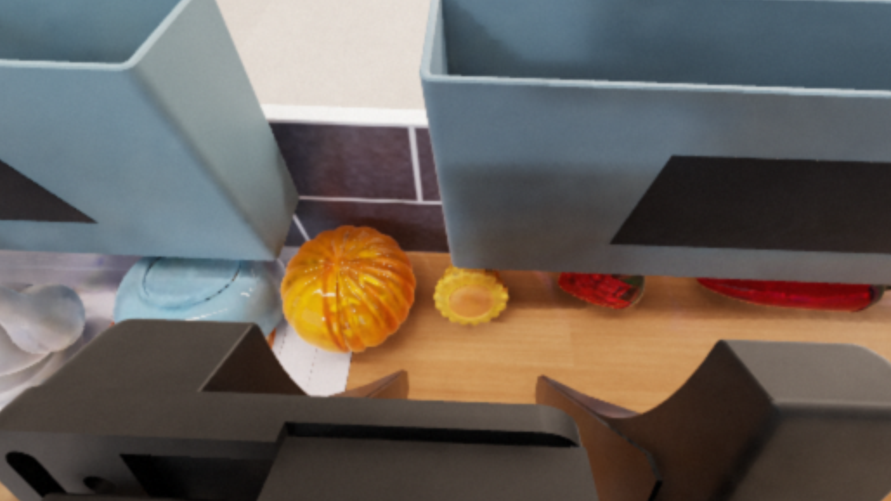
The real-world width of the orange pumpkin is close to 0.062 m.
